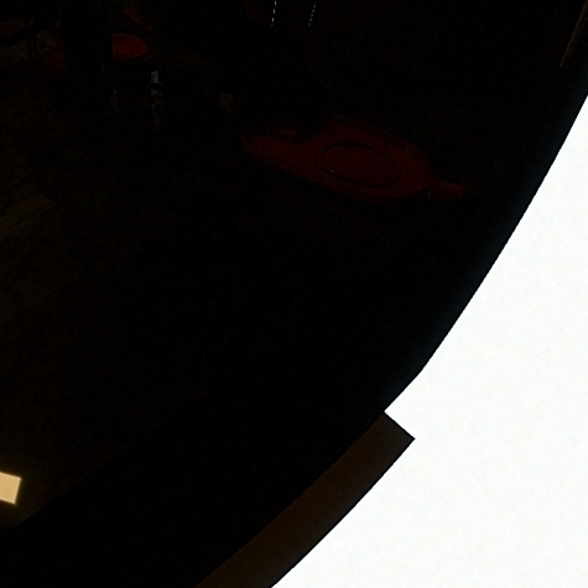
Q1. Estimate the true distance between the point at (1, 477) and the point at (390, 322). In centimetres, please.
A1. approximately 39.6 centimeters

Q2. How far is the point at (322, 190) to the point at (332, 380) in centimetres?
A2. approximately 19.1 centimeters

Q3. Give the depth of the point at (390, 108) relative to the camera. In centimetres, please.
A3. approximately 51.9 centimeters

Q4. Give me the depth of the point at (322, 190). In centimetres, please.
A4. approximately 36.6 centimeters

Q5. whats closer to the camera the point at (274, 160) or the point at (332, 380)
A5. the point at (274, 160)

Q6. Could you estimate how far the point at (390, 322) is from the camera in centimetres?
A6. approximately 46.9 centimeters

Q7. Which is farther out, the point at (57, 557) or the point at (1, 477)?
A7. the point at (57, 557)

